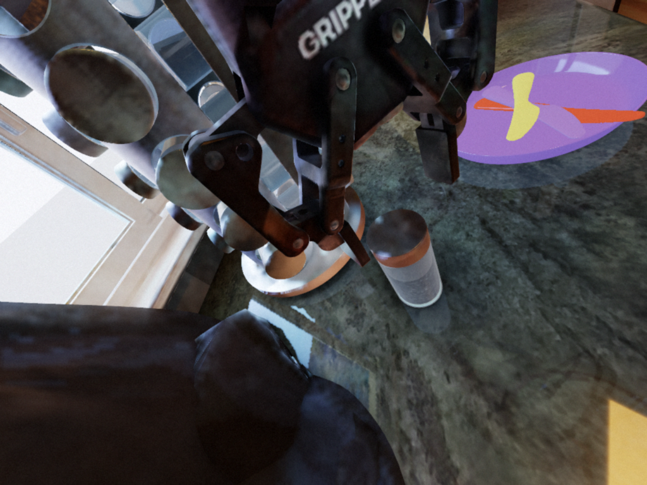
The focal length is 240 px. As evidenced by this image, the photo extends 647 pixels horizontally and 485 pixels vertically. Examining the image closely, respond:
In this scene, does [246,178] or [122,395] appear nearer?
[246,178]

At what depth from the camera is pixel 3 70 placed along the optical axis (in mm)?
169

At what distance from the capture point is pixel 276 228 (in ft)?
0.324

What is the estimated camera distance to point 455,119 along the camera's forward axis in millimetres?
120

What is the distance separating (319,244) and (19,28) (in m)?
0.240

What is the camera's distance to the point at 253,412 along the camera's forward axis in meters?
0.199

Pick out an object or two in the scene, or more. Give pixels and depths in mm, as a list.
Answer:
- spice jar [122,112]: 129 mm
- spice bottle [411,282]: 185 mm
- orange plastic knife [594,114]: 228 mm
- purple plastic knife [559,123]: 234 mm

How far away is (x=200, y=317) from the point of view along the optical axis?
1.019 ft

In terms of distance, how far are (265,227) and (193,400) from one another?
0.622ft

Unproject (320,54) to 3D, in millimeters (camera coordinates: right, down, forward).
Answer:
(-1, -61, 78)

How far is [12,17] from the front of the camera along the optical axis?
0.494 feet

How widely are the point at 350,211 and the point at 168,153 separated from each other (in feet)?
0.676

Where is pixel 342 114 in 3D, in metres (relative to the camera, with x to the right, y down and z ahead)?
(0.007, -0.045, 0.085)

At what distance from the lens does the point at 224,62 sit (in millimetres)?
166

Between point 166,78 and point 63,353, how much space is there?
0.661 feet

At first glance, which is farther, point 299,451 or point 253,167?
point 299,451

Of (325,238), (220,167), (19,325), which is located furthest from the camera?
(19,325)

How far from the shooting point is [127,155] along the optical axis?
167 mm
